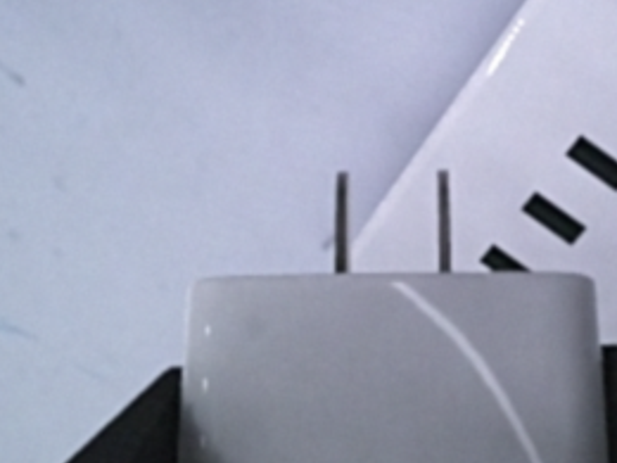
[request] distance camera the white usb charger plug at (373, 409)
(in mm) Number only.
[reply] 100
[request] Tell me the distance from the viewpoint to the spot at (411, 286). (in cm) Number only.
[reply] 10
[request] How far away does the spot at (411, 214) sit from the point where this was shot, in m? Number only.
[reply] 0.19
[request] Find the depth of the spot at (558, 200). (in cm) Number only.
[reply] 18
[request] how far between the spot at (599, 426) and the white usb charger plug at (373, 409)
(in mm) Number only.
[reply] 24
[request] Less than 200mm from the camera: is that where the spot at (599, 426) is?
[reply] yes
